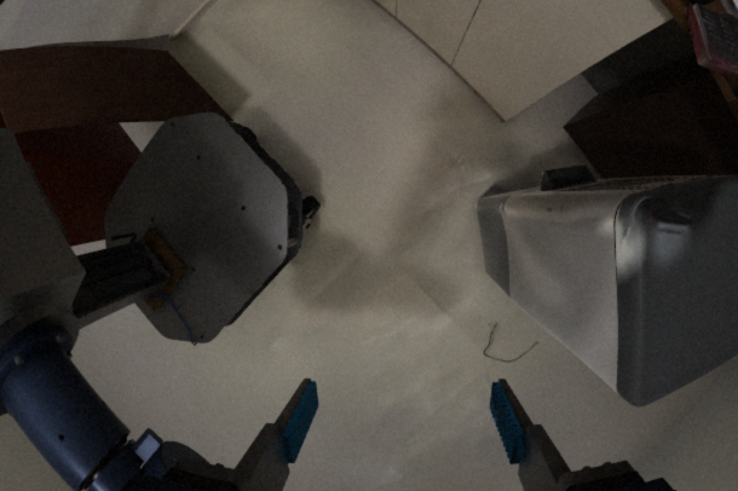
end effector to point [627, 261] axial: 20.6 cm
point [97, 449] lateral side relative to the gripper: Left
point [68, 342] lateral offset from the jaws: Left: 38.2 cm
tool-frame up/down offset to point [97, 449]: Down: 10.3 cm
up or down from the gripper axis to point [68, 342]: Down
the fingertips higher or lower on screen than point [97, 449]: Higher
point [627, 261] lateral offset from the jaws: Right: 26.6 cm
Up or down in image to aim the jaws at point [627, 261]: Up
